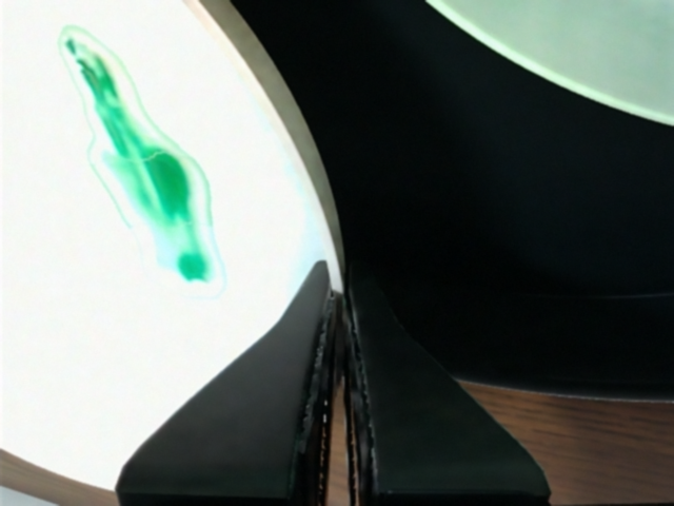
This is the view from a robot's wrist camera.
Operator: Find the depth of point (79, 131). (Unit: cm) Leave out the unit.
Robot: 17.0
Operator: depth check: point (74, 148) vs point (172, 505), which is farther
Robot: point (74, 148)
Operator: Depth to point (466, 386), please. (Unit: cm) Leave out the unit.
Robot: 25.0
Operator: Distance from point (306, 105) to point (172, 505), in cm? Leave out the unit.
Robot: 12.2
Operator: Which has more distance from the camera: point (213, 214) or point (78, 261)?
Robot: point (78, 261)
